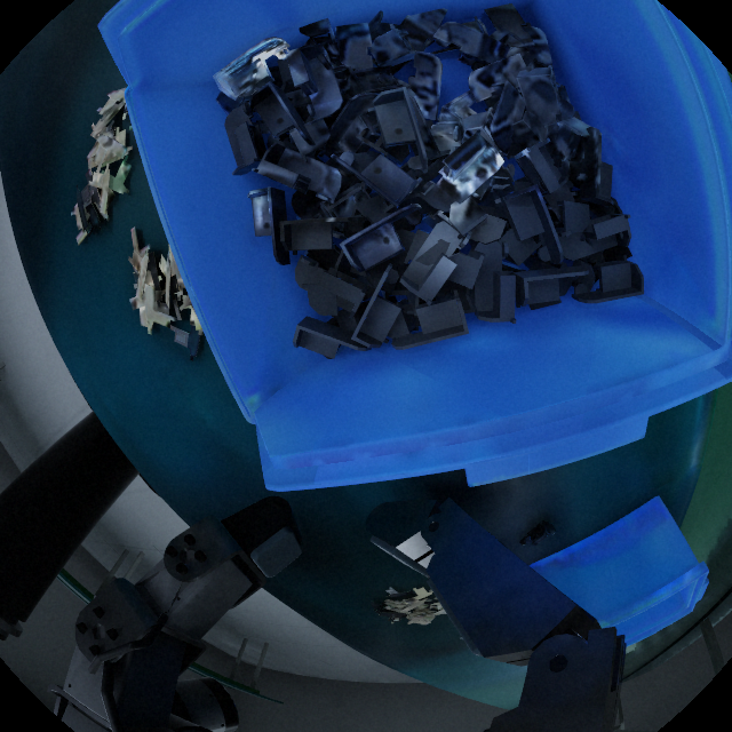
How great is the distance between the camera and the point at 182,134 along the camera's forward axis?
0.07 meters

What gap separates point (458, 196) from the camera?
74 mm

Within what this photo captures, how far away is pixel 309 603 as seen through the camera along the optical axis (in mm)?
237

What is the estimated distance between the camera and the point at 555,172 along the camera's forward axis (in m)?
0.07

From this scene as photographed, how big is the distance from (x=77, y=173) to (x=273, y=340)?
15.8cm

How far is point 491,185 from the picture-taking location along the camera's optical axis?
72 millimetres

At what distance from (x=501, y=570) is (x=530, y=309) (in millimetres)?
74

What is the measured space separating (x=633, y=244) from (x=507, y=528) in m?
0.16

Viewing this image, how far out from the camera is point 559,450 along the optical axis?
4.9 cm

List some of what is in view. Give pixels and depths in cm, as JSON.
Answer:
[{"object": "dark angular component", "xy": [375, 252], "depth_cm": 8.2}]

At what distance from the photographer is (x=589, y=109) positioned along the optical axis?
0.188 ft

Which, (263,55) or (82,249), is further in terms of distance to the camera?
(82,249)

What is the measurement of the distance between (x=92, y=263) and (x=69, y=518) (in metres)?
0.45

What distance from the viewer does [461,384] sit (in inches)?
2.65

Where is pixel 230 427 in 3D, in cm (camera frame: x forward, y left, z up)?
(15.0, 6.8, -3.1)

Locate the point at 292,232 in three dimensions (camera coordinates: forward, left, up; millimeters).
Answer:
(83, 21, 37)

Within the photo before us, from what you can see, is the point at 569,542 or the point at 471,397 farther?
the point at 569,542

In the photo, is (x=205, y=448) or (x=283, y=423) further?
(x=205, y=448)
